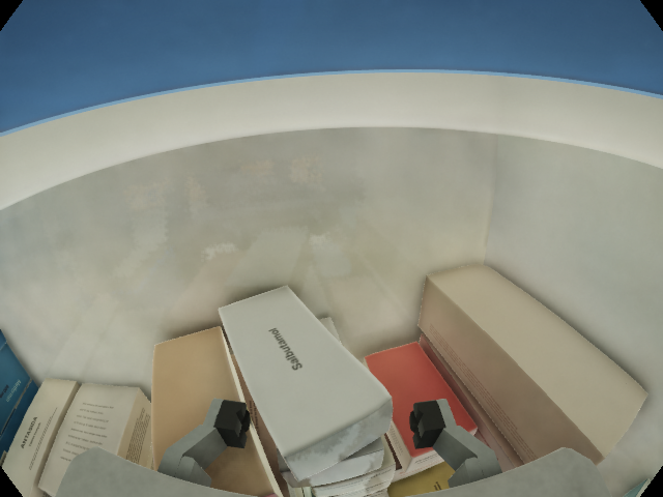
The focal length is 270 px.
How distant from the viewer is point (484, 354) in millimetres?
159

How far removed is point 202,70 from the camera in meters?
0.055

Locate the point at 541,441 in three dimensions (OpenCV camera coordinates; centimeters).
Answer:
(12.5, 11.5, 9.9)

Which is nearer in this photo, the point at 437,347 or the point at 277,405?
the point at 277,405

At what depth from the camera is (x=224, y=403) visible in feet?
0.327

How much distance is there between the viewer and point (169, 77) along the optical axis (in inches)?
2.07

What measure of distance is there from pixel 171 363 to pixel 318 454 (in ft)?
0.420

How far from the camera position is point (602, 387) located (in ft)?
0.292

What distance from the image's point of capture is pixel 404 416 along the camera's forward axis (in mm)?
172

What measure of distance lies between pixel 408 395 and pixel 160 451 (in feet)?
0.592

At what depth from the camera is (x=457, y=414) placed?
0.166m

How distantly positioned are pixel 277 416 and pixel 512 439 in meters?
0.157

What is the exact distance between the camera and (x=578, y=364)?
0.366 feet

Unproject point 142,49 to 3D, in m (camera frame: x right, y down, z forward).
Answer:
(-0.034, -0.036, 0.031)

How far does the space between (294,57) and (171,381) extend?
0.625 ft

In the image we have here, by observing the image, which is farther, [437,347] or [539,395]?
[437,347]

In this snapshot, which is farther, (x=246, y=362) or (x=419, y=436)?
(x=246, y=362)
